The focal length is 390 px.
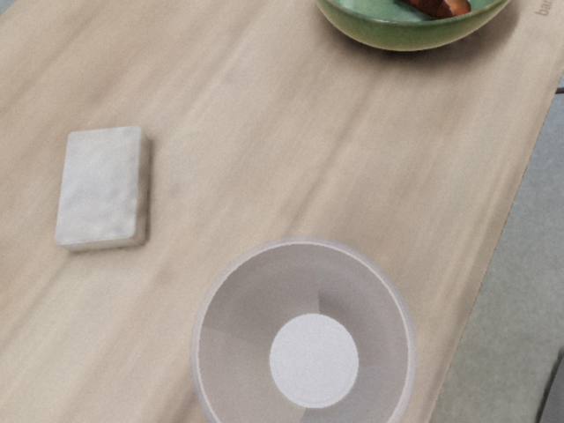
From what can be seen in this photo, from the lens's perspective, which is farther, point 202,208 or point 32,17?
point 32,17

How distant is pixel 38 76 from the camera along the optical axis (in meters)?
0.425

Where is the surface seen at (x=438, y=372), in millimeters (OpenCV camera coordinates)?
(105, 108, 262)

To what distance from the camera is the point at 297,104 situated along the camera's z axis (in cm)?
36.7

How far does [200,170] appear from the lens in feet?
1.150

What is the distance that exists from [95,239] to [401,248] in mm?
241

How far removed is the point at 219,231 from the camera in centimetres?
32.4

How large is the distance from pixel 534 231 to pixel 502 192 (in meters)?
0.531

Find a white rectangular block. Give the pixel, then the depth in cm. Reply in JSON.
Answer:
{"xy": [120, 160], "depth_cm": 33.8}

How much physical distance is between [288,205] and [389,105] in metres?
0.133

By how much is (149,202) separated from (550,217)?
74.9 cm

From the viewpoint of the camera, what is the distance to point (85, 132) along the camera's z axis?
35.5 centimetres

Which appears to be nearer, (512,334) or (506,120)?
(506,120)

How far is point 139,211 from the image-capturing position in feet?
1.061

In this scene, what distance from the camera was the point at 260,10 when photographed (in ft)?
1.393

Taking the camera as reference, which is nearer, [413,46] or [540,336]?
[413,46]

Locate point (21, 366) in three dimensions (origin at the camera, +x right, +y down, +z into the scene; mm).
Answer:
(-200, 119, 299)

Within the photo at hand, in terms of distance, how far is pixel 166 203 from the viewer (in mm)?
341
